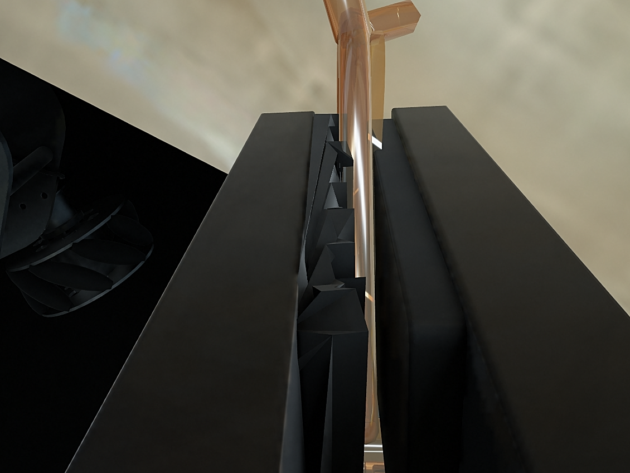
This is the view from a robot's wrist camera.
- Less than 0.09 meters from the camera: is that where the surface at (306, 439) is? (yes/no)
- yes
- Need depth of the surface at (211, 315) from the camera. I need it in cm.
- 3.3 centimeters, roughly.
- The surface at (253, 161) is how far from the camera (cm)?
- The depth is 5.8 centimeters.
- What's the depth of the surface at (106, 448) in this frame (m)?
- Roughly 0.025 meters from the viewpoint.
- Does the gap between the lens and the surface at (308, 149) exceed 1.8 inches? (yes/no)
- yes
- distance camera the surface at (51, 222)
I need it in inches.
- That's 31.6 inches.
